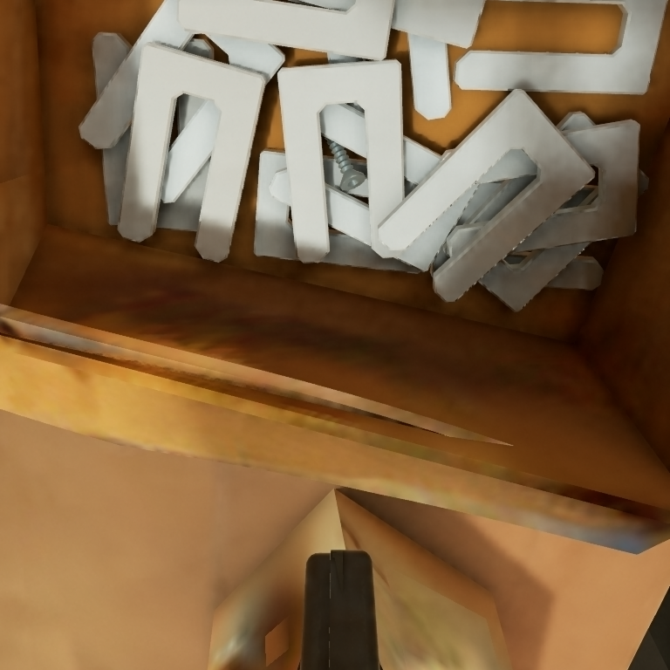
What's the depth to the surface at [485, 181], in m? Answer in JSON.
Answer:
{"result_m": 0.172}
What's the depth to the u-shaped packer seen at [298, 92], in m? Answer in JSON.
Answer:
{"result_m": 0.162}
What depth would a depth sensor at the camera report for the surface at [205, 31], in m? Answer in JSON.
Answer:
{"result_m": 0.157}
Please report the distance between the lens and the surface at [482, 295]. Give it in m. Answer in JSON.
Answer:
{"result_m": 0.202}
Find the depth of the surface at [362, 143]. Give it in m. Answer in JSON.
Answer:
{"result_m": 0.172}
In terms of distance to the camera, which is greater: the surface at [33, 378] or the surface at [270, 549]? Answer in JSON.
Answer:
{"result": "surface at [270, 549]"}
How far off is the surface at [484, 470] from whoever took this picture, in m? Answer in JSON.
Answer:
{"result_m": 0.125}
Could you work out the distance between the surface at [362, 143] and the u-shaped packer seen at [298, 92], in m? Answer in JSON.
Answer:
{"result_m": 0.021}
